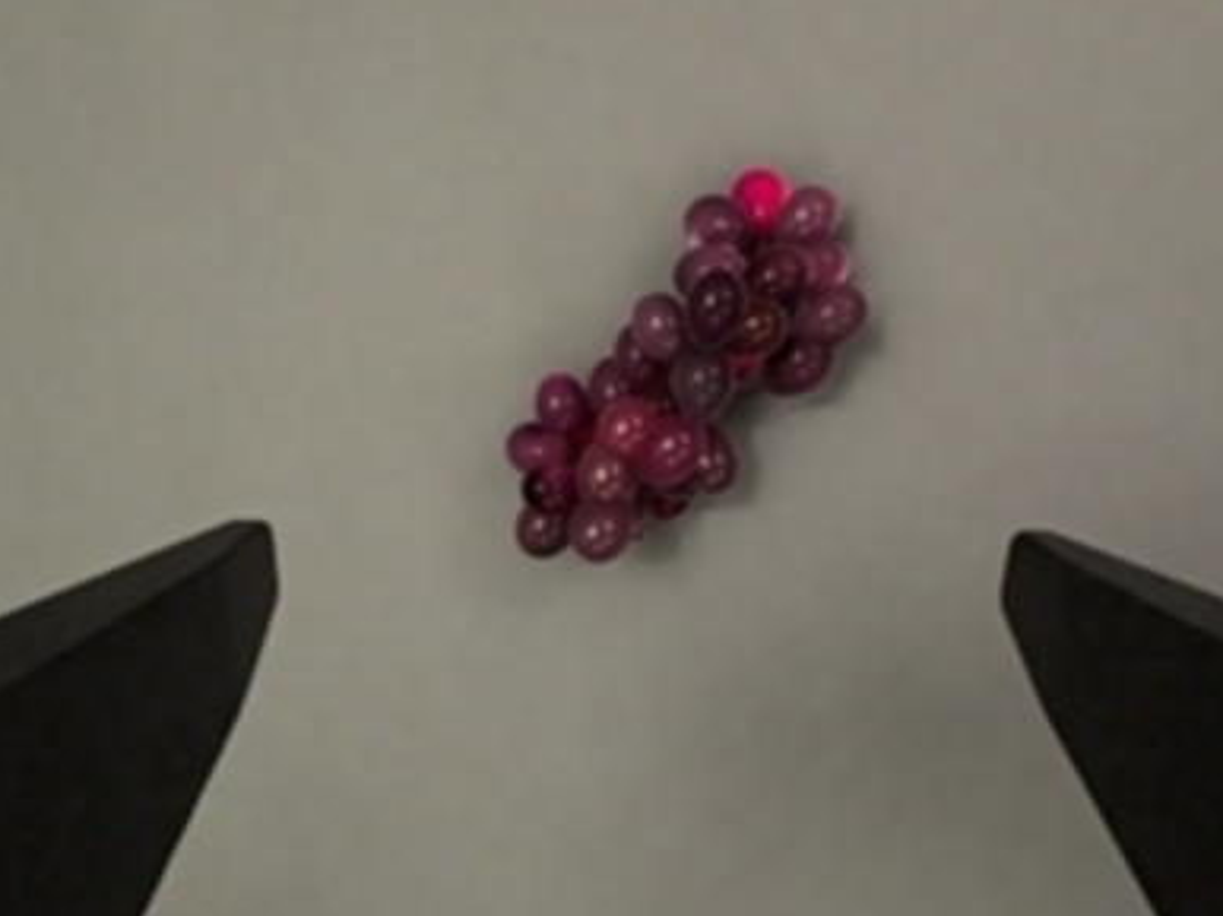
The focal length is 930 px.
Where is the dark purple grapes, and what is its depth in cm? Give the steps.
Pixel: (603, 496)
Opposite edges: (536, 557), (836, 198)
Span in pixels = √((836 − 536)² + (557 − 198)²) = 468 px
True span ≈ 13.6 cm
Depth = focal length × true span / span in pixels = 930 × 13.6 / 468 = 27.0 cm
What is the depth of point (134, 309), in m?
0.35
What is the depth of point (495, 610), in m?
0.31
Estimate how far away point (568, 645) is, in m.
0.31
